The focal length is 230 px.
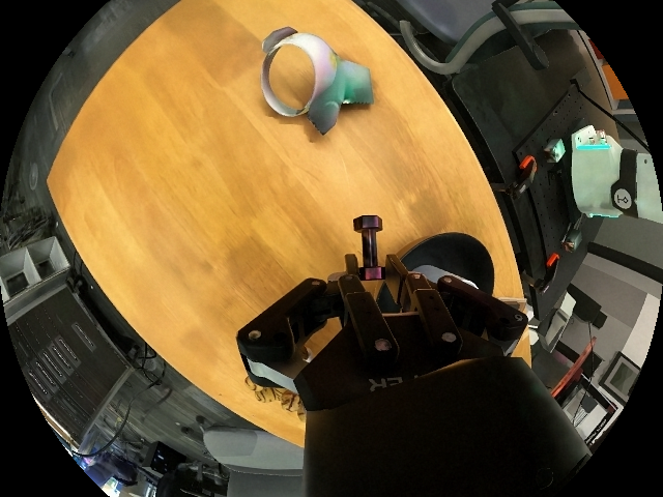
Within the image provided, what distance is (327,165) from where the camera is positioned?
0.825 ft

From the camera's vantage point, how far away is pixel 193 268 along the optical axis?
10.40 inches

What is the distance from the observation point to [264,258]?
272 mm

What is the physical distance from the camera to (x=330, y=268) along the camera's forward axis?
0.285 metres

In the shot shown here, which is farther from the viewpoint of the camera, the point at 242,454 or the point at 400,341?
the point at 242,454

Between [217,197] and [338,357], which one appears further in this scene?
[217,197]

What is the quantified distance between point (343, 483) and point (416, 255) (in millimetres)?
286

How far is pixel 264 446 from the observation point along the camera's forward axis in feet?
2.223

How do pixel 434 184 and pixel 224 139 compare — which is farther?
pixel 434 184

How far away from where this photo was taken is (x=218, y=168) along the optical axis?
9.32 inches

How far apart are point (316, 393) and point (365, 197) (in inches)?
9.30

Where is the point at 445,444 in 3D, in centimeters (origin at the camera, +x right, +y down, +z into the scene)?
(1.8, 3.1, 2.4)

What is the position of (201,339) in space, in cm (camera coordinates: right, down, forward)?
(-19.8, 13.8, 29.3)

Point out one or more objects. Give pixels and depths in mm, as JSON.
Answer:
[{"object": "teal white ring", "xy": [332, 76], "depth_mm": 191}, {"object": "small dark dumbbell", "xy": [368, 273], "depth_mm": 160}]

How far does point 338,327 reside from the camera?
31.0 centimetres

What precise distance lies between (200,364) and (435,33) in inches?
37.09

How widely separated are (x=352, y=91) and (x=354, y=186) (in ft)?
0.369

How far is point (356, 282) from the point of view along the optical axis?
12.0 centimetres
